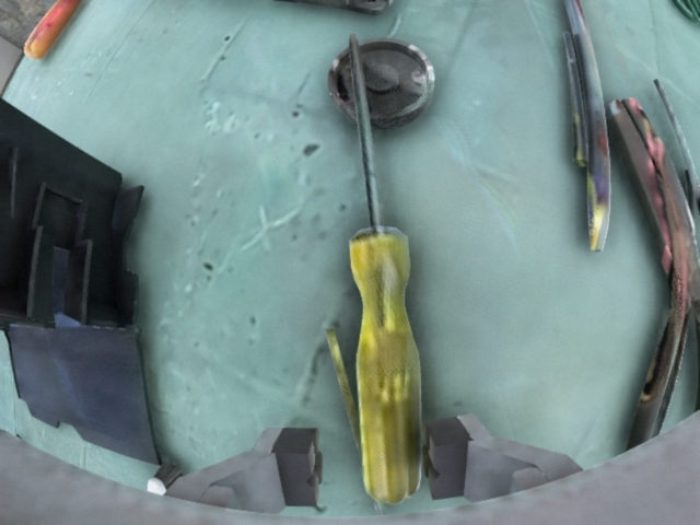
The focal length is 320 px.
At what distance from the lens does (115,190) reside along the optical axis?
115mm

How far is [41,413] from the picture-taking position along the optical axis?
120 millimetres

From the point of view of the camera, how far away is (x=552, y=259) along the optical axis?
9.3 centimetres

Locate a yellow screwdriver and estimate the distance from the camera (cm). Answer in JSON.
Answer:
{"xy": [382, 405], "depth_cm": 8.0}

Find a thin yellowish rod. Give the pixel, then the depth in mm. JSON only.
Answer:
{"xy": [337, 356], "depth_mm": 97}

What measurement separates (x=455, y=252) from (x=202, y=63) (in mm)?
139

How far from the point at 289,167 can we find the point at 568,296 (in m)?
0.106

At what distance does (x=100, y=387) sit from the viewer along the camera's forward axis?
109mm

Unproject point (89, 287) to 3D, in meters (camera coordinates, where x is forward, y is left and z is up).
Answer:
(0.098, 0.103, -0.010)

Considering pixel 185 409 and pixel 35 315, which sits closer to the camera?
pixel 35 315

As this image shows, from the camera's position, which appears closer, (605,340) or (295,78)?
(605,340)

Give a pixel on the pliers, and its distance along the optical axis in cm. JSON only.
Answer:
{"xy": [684, 281], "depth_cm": 7.2}

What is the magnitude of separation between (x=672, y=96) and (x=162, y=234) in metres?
0.246

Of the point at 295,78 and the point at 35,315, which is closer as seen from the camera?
the point at 35,315

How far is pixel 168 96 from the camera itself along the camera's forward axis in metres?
0.123

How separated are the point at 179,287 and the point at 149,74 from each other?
0.118 m

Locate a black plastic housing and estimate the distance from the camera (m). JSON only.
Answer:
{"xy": [46, 225], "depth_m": 0.080}

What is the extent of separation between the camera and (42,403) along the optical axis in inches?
4.68

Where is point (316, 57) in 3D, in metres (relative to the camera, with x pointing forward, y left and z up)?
(0.112, 0.014, 0.083)

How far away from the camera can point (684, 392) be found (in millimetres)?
76

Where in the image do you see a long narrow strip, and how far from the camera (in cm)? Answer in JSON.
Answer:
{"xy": [597, 182], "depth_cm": 8.4}

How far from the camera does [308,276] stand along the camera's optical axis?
105 mm
